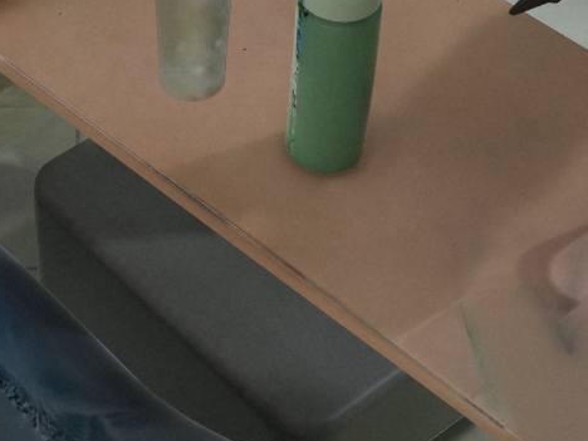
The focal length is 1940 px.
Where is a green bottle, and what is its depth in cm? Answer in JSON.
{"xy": [329, 147], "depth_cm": 164.1}
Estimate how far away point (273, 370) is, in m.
2.351
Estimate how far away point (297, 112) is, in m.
1.636
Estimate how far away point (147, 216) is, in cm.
252.7
